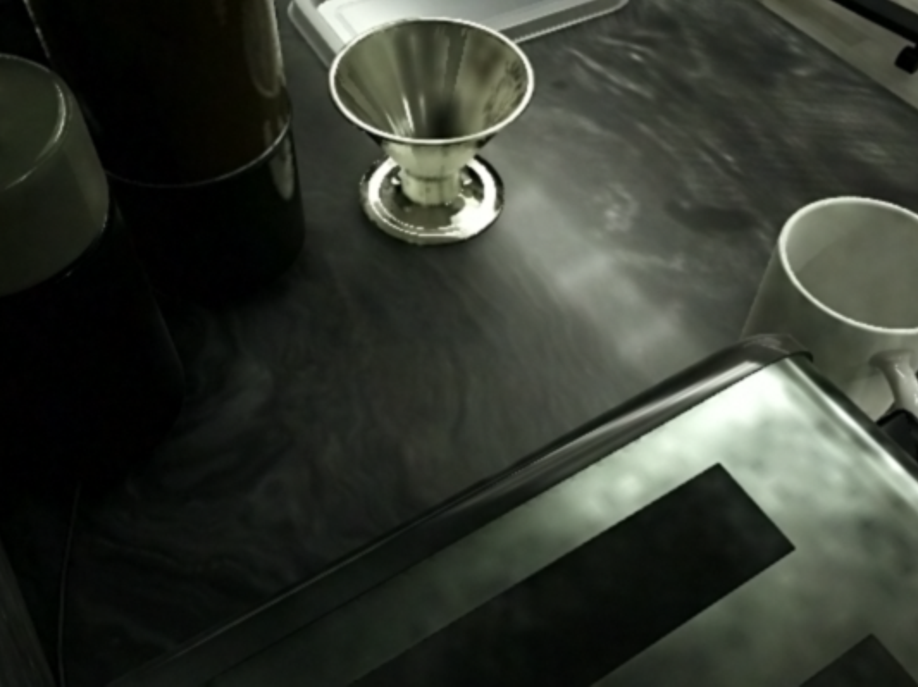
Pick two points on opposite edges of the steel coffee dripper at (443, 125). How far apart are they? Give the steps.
Real size ≈ 12.5 cm
Opposite edges: (413, 17), (474, 237)
Size in pixels = sqrt((474 - 413)^2 + (237 - 17)^2) = 228 px
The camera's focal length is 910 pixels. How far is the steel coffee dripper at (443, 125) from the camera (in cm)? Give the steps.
Distance = focal length * real size / size in pixels = 910 * 12.5 / 228 = 49.9 cm
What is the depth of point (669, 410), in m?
0.225
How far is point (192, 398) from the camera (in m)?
0.452
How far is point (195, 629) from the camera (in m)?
0.381
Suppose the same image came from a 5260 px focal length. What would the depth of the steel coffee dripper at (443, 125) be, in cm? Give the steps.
Distance = focal length * real size / size in pixels = 5260 * 12.5 / 228 = 288.4 cm
